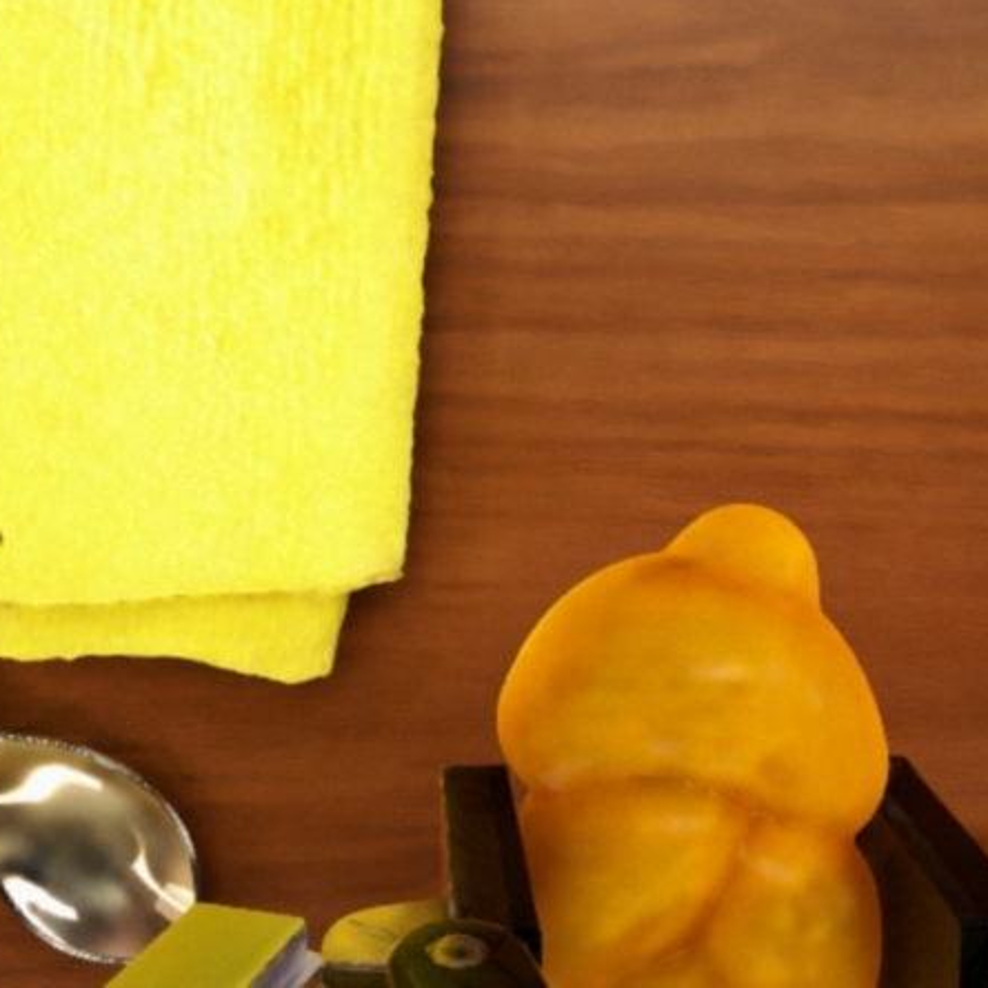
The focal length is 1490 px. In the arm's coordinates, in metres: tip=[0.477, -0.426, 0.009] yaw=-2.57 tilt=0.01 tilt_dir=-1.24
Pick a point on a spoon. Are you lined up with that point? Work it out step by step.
Spoon: pixel (67, 851)
Going straight down, the gripper lands at: (588, 656)
Offset right in the picture ≈ -0.082 m
Offset up in the picture ≈ -0.029 m
Picture right, in the arm's axes = (cos(yaw), sin(yaw)) = (cos(-2.57), sin(-2.57)) = (-0.841, -0.541)
Picture up, in the arm's axes = (-sin(yaw), cos(yaw)) = (0.541, -0.841)
Move = offset right · picture right + offset up · picture up = -0.082 · (-0.841, -0.541) + (-0.029) · (0.541, -0.841) = (0.053, 0.069) m
Goal = tip + move = (0.477, -0.426) + (0.053, 0.069) = (0.530, -0.357) m
Distance to move = √(0.053² + 0.069²) = 0.087 m
Lined up (within 0.02 m)? 0.087 ≥ 0.02, so no
